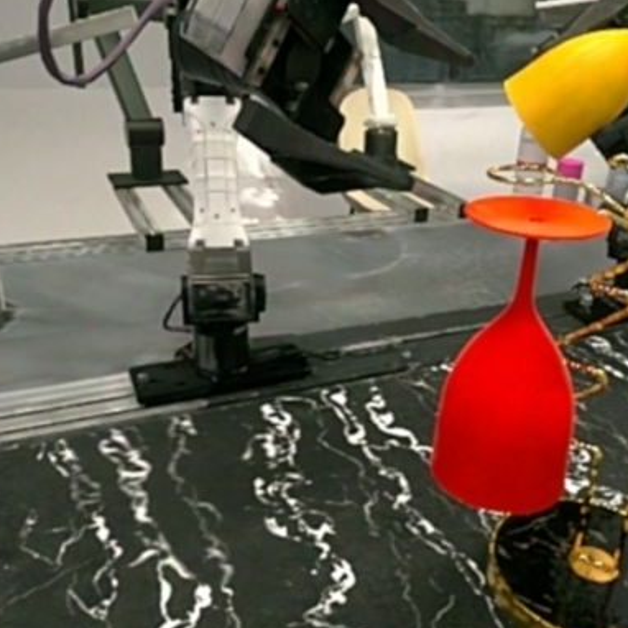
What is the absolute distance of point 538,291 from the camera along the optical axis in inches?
42.65

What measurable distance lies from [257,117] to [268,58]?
0.153ft

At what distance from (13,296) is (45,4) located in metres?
0.659

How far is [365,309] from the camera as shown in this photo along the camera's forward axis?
39.63 inches

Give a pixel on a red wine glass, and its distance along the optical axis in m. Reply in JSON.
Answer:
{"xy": [502, 403], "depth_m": 0.389}

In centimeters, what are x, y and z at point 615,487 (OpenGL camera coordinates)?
(28.1, -16.1, -65.8)

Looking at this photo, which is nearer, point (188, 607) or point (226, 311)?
point (188, 607)

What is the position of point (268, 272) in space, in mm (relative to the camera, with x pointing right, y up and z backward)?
(-70, 66, -1127)

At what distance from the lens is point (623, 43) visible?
55.0cm

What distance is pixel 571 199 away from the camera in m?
1.399

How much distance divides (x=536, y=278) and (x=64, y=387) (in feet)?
2.379

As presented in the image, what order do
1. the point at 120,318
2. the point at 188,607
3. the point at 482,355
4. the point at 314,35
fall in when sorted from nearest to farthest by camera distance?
the point at 482,355, the point at 314,35, the point at 188,607, the point at 120,318

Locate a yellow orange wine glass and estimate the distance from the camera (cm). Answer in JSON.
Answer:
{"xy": [612, 68], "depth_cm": 54.9}

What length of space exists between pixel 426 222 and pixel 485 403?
1.028m

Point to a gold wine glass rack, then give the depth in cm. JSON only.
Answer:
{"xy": [551, 579], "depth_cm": 52.7}

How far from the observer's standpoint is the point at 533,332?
393mm

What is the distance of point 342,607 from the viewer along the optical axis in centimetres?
52.7

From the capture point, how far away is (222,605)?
527 millimetres

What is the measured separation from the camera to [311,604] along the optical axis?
529 millimetres

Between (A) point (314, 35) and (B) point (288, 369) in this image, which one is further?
(B) point (288, 369)
